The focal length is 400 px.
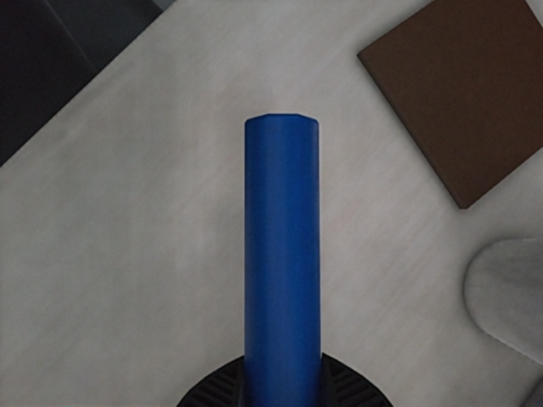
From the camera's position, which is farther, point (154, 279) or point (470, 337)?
point (470, 337)

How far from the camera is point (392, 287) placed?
0.682 ft

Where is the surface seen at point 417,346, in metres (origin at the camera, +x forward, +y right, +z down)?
(0.209, 0.077, 0.076)

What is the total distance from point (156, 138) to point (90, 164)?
1.26 inches

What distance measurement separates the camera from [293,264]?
109 millimetres

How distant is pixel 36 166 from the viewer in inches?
7.04

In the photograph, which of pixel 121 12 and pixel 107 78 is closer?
pixel 107 78

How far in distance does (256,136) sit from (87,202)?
0.107 metres

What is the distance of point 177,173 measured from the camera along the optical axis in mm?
190

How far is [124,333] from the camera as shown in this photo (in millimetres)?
183

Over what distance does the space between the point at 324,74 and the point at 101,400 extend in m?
0.189

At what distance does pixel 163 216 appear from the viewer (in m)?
0.188

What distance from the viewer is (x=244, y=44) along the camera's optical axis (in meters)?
0.198

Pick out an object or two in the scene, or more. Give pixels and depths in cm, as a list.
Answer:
- blue pipe [273,357]: 10.8 cm

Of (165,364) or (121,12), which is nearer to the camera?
(165,364)

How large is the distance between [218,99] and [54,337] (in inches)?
5.23

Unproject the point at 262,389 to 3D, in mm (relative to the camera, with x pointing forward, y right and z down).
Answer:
(108, -2, 51)

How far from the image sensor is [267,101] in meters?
0.199
